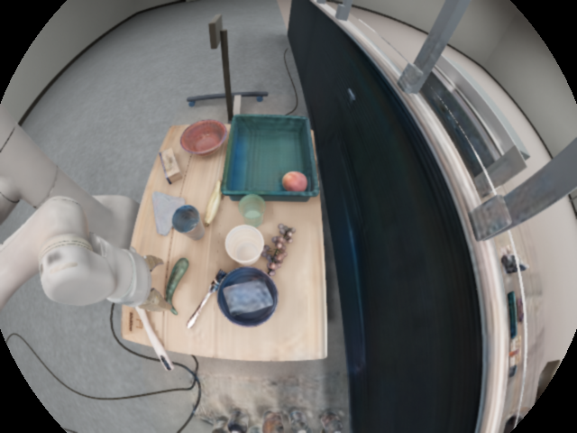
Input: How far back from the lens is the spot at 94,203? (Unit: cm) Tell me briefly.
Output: About 54.8 centimeters from the camera.
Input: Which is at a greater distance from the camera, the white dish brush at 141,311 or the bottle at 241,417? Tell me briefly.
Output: The bottle is the farther one.
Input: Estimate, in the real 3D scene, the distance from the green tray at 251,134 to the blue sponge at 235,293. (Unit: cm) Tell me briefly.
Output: About 55.3 centimeters, straight-line.
